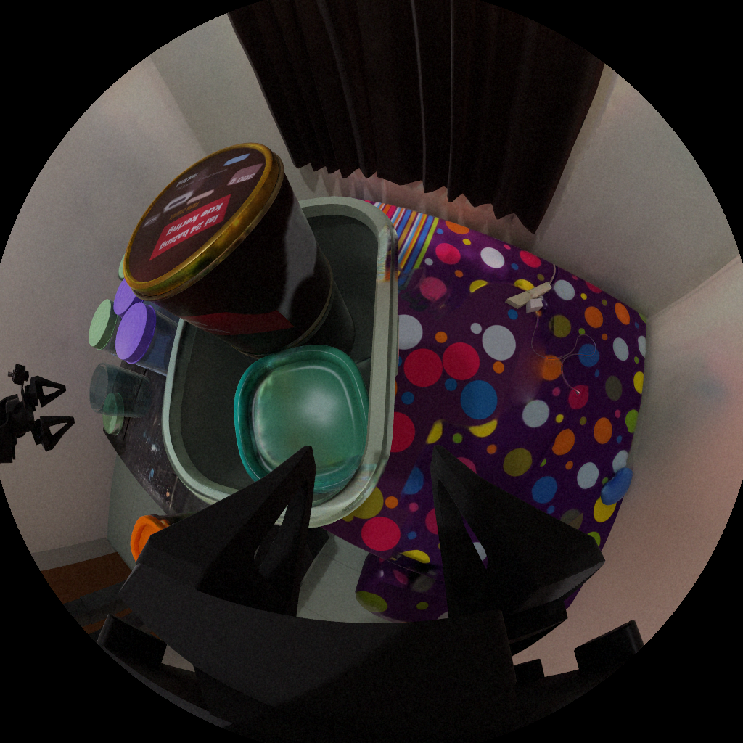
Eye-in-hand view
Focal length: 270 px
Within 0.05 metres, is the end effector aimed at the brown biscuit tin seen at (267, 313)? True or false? false
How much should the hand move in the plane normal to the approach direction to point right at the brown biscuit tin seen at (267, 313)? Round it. left: 0.07 metres, then up: 0.04 metres
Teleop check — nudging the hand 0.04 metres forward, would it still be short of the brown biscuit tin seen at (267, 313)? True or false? true
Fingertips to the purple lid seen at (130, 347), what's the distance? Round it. roughly 0.40 metres
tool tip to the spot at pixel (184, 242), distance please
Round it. roughly 0.15 metres
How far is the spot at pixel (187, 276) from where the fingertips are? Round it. roughly 0.13 metres
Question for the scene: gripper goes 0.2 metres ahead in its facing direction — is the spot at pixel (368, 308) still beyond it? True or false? true
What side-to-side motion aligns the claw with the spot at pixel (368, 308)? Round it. left: 0.01 metres
